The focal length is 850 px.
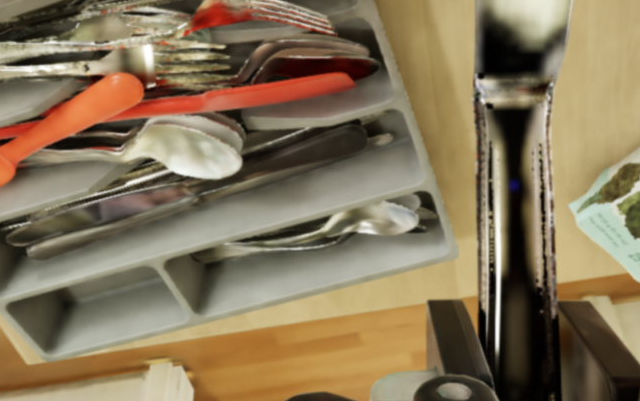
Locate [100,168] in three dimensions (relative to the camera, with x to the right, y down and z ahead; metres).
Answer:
(-0.132, -0.019, 0.511)

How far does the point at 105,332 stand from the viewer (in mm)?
604

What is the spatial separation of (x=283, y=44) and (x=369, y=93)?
5.8 centimetres

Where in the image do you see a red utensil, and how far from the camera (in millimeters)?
(209, 105), 470 millimeters

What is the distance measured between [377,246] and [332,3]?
0.635ft

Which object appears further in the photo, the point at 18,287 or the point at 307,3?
the point at 18,287

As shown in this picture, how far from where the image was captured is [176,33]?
0.433 meters

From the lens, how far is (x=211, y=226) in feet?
1.786

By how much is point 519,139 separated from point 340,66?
1.117 ft

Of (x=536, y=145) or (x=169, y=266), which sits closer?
(x=536, y=145)

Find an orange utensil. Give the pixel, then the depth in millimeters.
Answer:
[124,93], 463 millimeters

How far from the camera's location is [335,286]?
1.860ft

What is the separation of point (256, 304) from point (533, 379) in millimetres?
434

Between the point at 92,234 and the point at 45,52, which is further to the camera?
the point at 92,234

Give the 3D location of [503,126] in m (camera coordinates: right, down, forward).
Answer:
(0.032, -0.013, 0.147)

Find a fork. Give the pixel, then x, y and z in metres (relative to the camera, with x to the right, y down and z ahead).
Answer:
[143,62], at (-0.099, -0.077, 0.474)

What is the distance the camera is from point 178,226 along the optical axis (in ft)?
1.822

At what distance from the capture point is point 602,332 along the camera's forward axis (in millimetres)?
148

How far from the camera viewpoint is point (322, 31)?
42.2 centimetres

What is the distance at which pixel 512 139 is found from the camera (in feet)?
0.483
